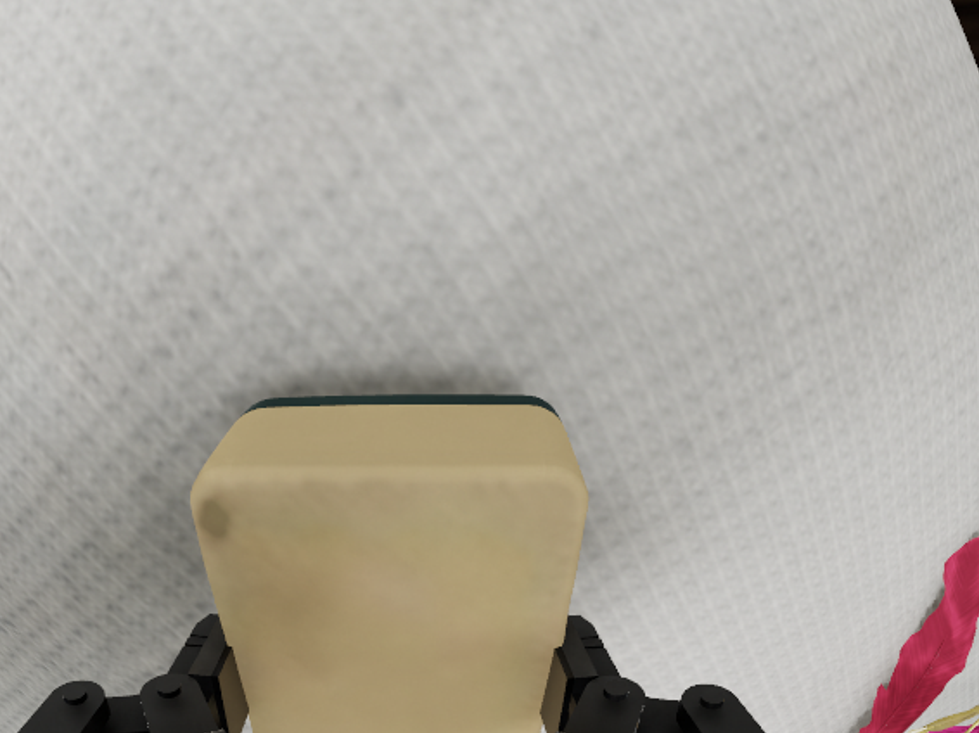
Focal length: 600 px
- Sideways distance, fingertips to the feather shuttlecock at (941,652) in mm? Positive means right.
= 270
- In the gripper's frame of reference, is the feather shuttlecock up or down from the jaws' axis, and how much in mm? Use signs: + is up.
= -71
